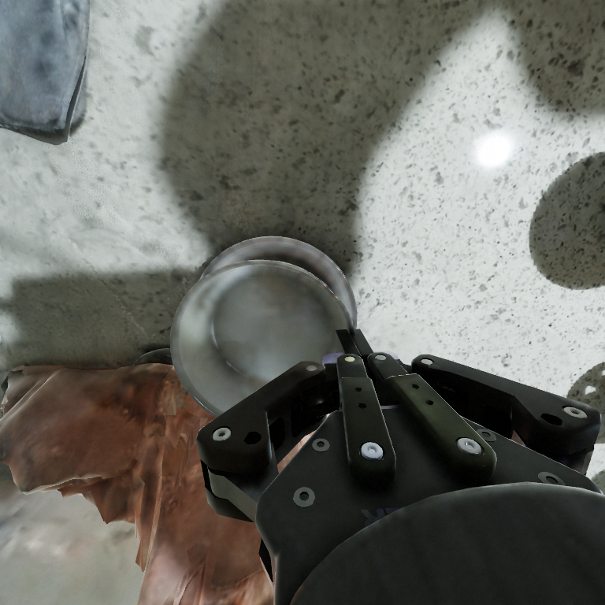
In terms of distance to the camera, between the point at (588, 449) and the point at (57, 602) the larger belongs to the point at (57, 602).
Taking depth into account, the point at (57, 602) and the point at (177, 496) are 17.8 centimetres apart.
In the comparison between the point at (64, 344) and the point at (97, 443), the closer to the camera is the point at (97, 443).
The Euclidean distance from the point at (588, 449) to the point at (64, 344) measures 35.8 centimetres.
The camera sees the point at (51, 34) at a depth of 19.1 centimetres.
